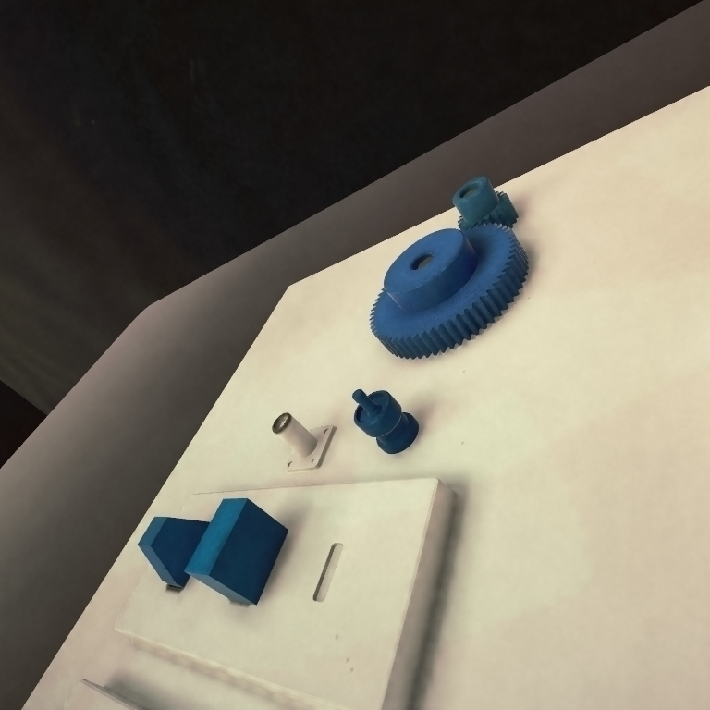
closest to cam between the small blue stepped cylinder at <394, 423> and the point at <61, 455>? The small blue stepped cylinder at <394, 423> is nearer.
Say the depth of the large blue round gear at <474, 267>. Close to 171 millimeters.
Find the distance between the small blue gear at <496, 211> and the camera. I'd say 192 millimeters.
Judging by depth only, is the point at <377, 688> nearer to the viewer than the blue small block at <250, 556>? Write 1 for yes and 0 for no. 1
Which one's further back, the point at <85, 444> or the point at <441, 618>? The point at <85, 444> is deeper.
